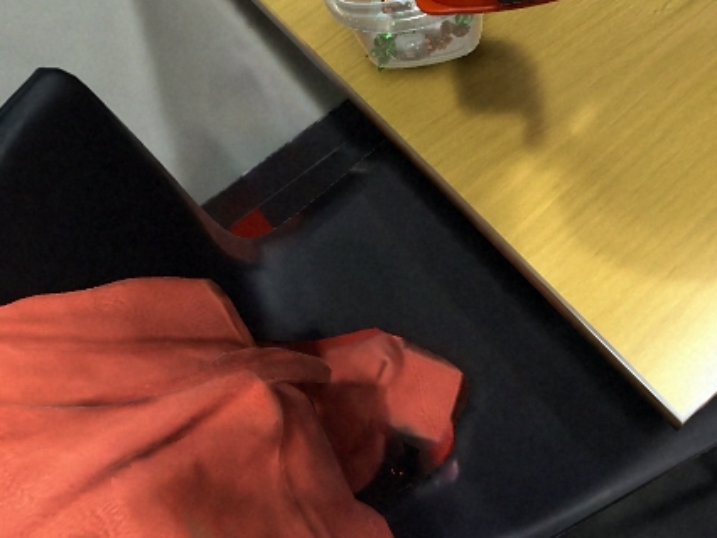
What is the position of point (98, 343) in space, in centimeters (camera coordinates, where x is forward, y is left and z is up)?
(36.8, 14.9, -4.2)

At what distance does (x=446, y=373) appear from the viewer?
60.1 centimetres

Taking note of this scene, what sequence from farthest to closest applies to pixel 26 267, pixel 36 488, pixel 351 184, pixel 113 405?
pixel 351 184 → pixel 26 267 → pixel 113 405 → pixel 36 488

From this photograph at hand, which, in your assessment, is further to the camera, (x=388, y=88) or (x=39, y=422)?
(x=388, y=88)

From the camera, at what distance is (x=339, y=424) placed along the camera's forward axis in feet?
1.834

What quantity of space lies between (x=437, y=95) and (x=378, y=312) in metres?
0.311

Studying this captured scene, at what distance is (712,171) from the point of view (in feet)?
1.090

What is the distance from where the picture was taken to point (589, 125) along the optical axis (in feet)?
1.212

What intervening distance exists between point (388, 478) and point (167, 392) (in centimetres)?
24.8

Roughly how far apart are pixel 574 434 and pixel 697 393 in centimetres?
26.4

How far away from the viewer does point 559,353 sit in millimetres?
577

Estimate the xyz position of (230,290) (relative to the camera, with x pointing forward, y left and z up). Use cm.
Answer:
(67.1, 13.6, -2.2)

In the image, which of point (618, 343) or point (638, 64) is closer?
point (618, 343)

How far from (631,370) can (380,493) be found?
10.80 inches

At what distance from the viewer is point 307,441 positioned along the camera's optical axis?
0.411 metres

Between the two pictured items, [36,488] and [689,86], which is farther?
[689,86]

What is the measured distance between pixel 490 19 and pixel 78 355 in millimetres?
355

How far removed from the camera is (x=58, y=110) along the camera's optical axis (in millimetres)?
469

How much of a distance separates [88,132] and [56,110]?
3.1 cm

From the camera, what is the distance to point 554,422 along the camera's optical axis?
0.551 meters

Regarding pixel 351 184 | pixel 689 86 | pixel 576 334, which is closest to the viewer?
pixel 689 86

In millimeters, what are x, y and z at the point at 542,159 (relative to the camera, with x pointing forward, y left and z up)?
(370, -119, 71)

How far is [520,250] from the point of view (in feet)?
1.145
